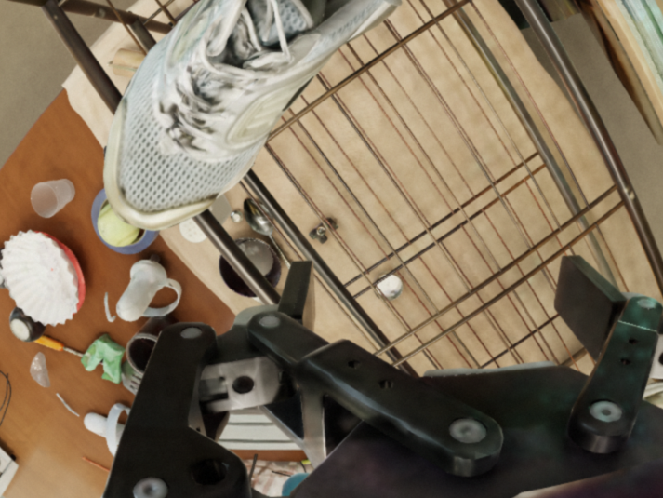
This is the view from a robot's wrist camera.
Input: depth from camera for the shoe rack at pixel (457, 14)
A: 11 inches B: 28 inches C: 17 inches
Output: C
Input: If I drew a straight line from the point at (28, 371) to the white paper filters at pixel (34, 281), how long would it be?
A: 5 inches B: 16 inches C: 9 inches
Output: C
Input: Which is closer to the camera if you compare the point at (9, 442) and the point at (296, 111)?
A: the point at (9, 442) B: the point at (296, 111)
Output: B
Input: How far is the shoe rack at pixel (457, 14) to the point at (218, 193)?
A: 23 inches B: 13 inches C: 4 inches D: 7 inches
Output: B
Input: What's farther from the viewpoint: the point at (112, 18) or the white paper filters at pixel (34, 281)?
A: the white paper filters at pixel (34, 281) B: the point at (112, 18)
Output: A
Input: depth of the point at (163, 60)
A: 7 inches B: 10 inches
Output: B
